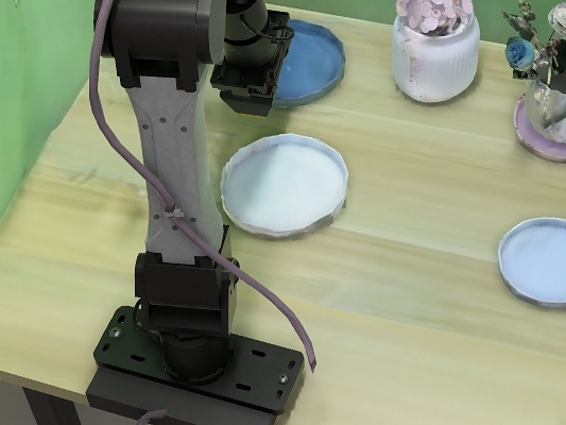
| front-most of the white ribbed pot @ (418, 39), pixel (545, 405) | Pixel (545, 405) |
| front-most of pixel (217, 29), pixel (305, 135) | Pixel (217, 29) |
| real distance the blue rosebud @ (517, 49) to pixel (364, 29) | 30 centimeters |
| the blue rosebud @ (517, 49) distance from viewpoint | 128 centimeters |
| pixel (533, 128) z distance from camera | 141 centimeters |
